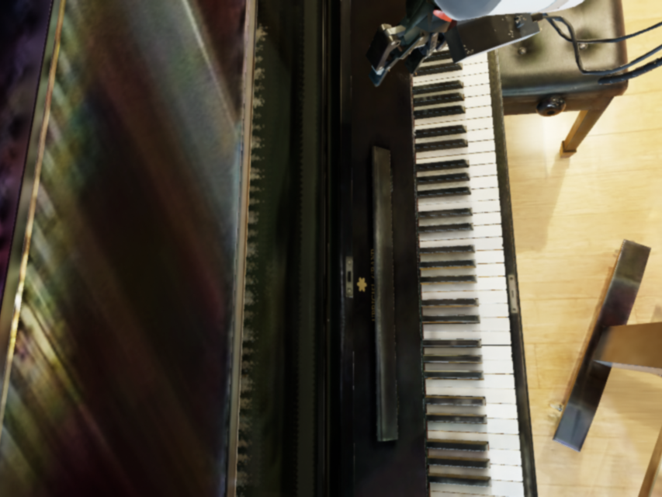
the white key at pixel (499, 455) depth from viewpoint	748 mm
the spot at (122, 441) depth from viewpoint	305 mm
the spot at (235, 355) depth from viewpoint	307 mm
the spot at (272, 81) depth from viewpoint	549 mm
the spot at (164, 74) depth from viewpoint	363 mm
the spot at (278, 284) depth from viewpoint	535 mm
